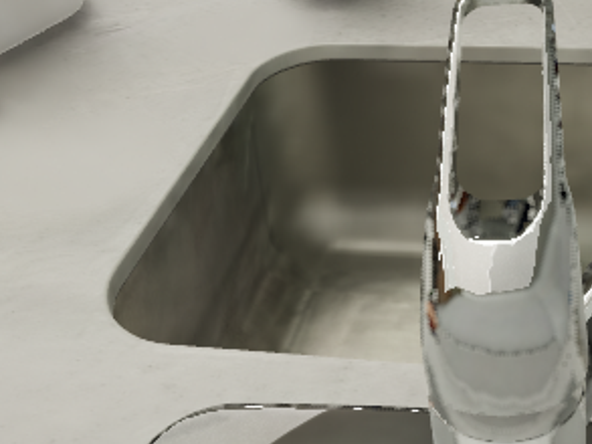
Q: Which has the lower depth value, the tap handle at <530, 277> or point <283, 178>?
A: The tap handle at <530, 277>
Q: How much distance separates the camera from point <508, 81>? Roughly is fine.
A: Approx. 22 inches
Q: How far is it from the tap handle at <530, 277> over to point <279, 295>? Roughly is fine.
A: Approx. 16 inches
